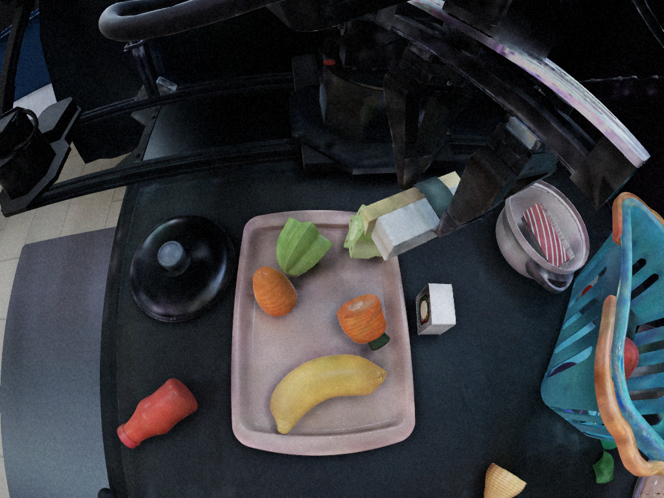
Measured from the camera, the black round cookware at (193, 263) sits behind the yellow banana toy at (292, 406) by 2.6 in.
For the teal basket at (597, 382) versus the green toy food at (295, 244), closer to the camera is the teal basket.
The distance between the lens and point (586, 113) is 2.4 in.
For point (56, 268) versus the orange toy carrot at (355, 318), closer to the camera is the orange toy carrot at (355, 318).
The 3D distance between the teal basket at (597, 382) and the green toy food at (295, 244) comes to 10.0 in.
